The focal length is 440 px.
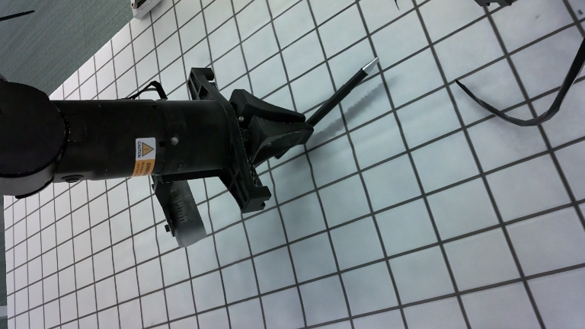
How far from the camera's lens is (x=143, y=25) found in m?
0.621

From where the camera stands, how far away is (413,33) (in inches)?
14.84

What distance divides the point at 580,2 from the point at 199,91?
293mm

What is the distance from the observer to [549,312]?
292 millimetres

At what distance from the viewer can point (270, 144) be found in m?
0.384

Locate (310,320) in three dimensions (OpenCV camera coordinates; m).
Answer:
(0.016, 0.141, 0.398)

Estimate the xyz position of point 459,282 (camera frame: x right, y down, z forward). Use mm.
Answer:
(125, 88, 329)

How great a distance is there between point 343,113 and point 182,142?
0.158 m

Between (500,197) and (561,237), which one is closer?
(561,237)

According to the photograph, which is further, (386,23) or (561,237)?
(386,23)

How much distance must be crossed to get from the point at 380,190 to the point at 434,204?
0.048m

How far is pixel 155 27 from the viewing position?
603 mm

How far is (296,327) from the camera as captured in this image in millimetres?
404

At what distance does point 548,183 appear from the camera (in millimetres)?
303

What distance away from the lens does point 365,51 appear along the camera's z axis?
402mm

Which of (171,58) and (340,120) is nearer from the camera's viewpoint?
(340,120)

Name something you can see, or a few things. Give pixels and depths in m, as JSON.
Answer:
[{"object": "black pen", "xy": [343, 90], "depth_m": 0.385}]

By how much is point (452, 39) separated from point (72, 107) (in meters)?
0.289
